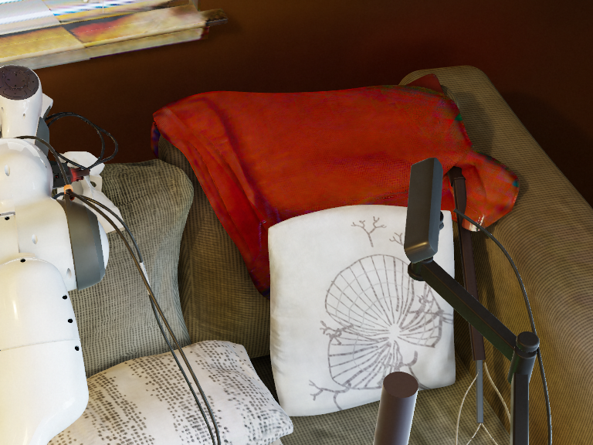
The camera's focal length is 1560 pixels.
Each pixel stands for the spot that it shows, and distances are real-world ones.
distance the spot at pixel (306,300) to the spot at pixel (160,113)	1.4 feet
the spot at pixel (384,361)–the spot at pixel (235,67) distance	2.3 feet
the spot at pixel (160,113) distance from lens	9.1 feet
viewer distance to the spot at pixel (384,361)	9.4 feet
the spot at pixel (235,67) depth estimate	10.3 feet
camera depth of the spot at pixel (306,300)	9.0 feet
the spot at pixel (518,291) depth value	9.3 feet
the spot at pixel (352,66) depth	10.7 feet
